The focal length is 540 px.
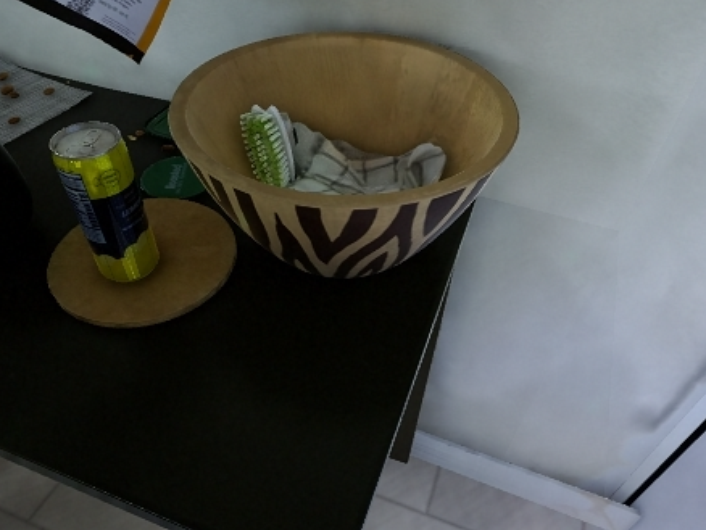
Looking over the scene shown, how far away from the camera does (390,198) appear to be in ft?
1.276

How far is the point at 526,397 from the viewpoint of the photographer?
92.9cm

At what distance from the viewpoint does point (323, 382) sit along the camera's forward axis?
455mm

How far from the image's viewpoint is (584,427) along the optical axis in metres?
0.954

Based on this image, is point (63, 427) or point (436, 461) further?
point (436, 461)

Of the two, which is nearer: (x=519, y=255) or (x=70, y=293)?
(x=70, y=293)

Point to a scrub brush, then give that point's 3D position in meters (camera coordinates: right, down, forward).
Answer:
(278, 147), at (-0.076, -0.119, 0.551)

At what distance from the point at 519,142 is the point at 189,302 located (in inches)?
16.09

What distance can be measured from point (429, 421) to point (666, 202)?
0.645 meters

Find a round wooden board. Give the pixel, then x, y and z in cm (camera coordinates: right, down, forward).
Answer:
(210, 242), at (-14.8, -2.3, 56.2)

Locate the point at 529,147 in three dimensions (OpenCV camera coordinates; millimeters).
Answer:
(204, -136, 630)

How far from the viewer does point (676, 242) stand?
651 millimetres

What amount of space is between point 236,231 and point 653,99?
0.450m

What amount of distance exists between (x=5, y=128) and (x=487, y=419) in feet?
2.973

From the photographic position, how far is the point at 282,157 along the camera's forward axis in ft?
1.866

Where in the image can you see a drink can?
(102, 150)

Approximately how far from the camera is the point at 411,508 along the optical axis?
1110mm

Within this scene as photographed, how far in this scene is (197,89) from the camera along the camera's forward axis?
0.510 metres

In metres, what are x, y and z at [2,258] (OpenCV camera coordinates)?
(-0.356, -0.006, 0.547)

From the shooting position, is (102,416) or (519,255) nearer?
(102,416)
